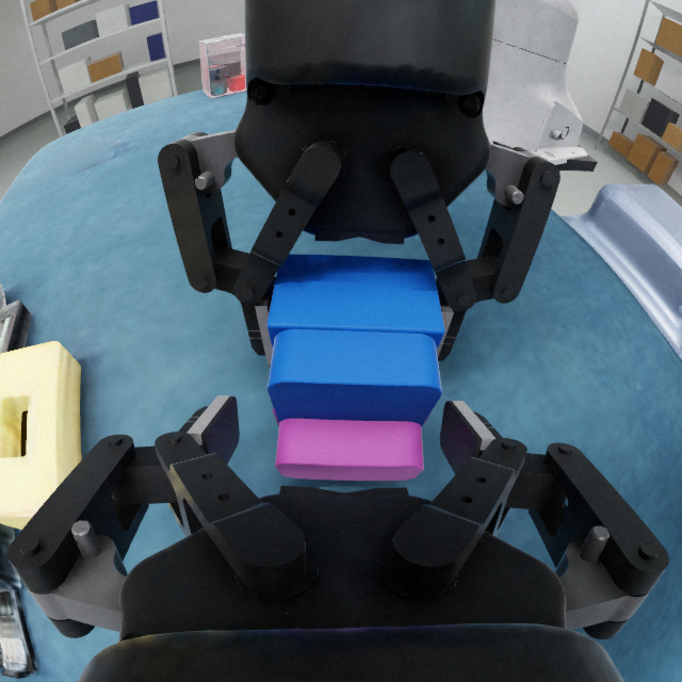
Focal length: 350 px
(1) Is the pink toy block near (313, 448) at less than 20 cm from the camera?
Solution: Yes
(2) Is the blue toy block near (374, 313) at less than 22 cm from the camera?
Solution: Yes
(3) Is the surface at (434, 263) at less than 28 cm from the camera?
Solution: Yes
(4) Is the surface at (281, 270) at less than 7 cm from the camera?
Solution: No
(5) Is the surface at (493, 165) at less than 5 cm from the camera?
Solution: No
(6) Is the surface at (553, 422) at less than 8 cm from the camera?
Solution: No
